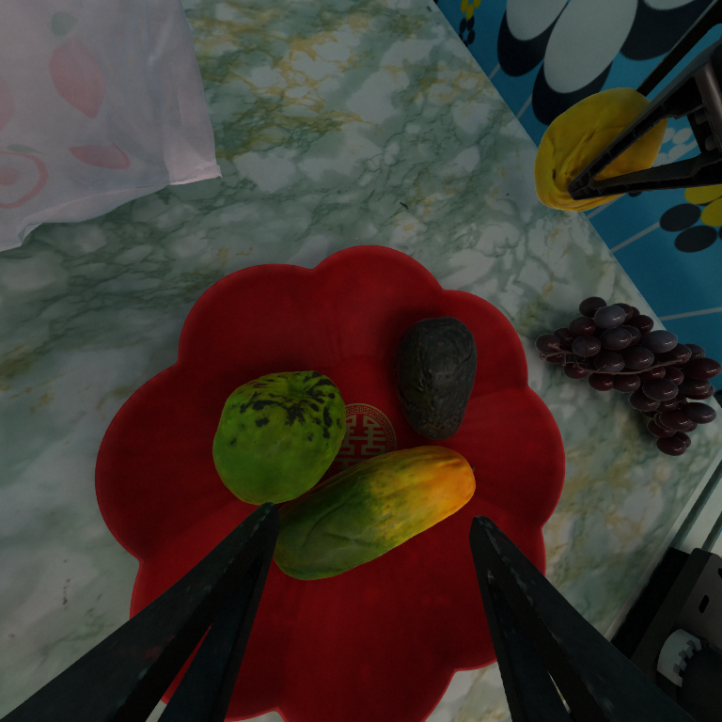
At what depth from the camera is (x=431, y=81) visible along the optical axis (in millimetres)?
271

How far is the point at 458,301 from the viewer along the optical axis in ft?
0.56

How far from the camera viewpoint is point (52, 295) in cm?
15.7

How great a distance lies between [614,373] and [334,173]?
0.30m

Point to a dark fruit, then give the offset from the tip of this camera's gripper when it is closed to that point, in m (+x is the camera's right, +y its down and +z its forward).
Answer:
(430, 379), offset (0.037, -0.048, 0.053)

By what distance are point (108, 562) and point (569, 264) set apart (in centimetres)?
45.7

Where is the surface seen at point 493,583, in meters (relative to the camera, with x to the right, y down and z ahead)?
(0.040, 0.067, 0.073)

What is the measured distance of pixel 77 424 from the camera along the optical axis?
14.8 cm

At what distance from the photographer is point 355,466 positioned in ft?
0.51

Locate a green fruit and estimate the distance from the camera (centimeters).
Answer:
(280, 414), 10.2 centimeters

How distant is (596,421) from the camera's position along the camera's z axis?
23.6 centimetres

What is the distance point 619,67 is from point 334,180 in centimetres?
32.8

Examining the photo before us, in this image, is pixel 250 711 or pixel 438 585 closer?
pixel 250 711

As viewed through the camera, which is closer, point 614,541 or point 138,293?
point 138,293

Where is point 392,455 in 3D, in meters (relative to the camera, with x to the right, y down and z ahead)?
(0.020, 0.060, 0.154)

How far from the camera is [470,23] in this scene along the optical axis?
0.33 m

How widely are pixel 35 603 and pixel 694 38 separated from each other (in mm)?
512

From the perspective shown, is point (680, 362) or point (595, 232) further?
point (595, 232)

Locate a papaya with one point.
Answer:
(351, 528)

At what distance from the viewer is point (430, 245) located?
230 mm
